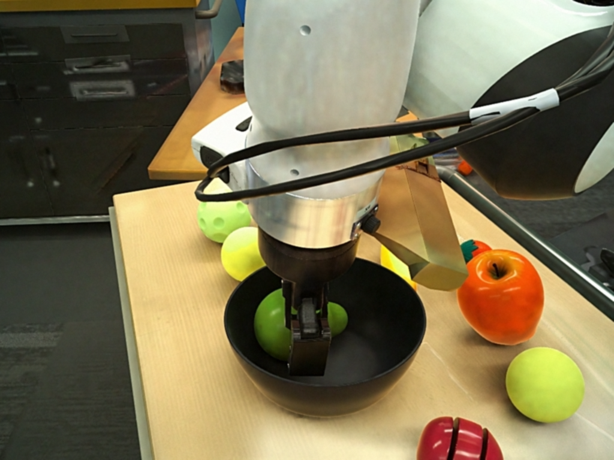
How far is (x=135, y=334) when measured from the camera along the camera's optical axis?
1.843ft

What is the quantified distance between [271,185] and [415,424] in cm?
30.5

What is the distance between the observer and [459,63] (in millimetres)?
288

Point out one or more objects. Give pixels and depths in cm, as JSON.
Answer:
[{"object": "yellow-green ball", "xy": [550, 372], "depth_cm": 44.0}, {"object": "orange-red toy apple", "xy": [494, 310], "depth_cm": 49.1}]

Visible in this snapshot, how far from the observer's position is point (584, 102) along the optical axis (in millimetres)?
257

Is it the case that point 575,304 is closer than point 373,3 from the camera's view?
No

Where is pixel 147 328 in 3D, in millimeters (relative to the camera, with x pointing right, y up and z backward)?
(-158, -98, -569)

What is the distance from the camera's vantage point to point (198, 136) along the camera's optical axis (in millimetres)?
383

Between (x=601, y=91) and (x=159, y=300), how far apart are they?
0.472 meters

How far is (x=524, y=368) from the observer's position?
451 mm

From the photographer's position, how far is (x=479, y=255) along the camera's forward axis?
525 mm

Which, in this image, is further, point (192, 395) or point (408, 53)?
point (192, 395)

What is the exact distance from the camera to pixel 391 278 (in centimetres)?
53.4

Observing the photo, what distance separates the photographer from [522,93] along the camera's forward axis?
10.47 inches

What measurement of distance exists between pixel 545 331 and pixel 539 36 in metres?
0.367

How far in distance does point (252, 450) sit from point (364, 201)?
232mm

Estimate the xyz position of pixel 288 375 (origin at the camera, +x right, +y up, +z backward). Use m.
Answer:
(-0.017, -0.129, -0.511)
